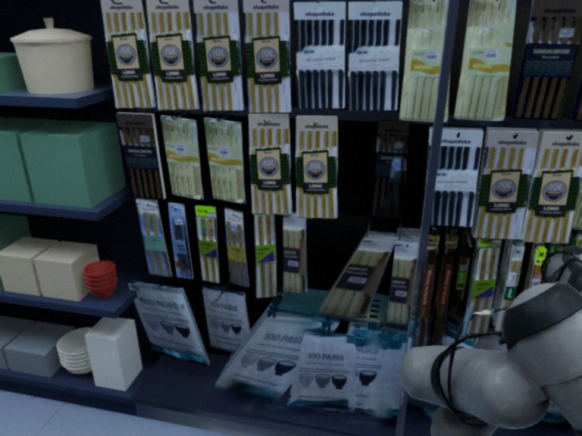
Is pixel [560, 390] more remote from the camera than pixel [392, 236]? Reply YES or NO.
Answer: NO.
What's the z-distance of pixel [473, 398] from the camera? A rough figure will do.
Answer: 0.7m.
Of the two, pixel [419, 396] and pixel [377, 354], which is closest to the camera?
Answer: Pixel [419, 396].
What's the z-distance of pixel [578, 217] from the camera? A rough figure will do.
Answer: 1.4m.
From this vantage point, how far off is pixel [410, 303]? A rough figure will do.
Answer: 1.5m.
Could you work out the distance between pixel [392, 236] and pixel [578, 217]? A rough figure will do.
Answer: 0.5m.
